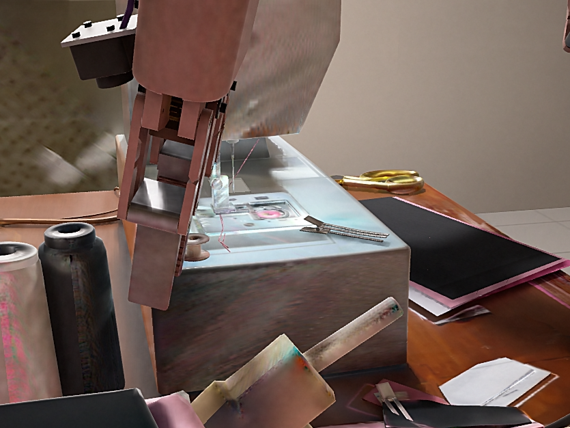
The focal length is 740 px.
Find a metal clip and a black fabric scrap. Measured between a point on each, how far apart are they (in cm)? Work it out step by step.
Metal clip: pixel (322, 229), depth ≈ 50.3 cm
Black fabric scrap: pixel (495, 417), depth ≈ 43.4 cm
Difference in the image plane ≈ 14.6 cm
Depth difference = 50.3 - 43.4 = 6.9 cm
Total distance = √(difference in the image plane² + depth difference²) = √(14.6² + 6.9²) = 16.1 cm
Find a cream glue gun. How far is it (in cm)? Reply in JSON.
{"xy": [259, 400], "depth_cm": 30.4}
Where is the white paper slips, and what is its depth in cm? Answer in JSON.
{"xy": [489, 391], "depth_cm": 46.8}
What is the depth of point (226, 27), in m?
0.276
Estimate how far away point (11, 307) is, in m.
0.396
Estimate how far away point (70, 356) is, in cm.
43.6
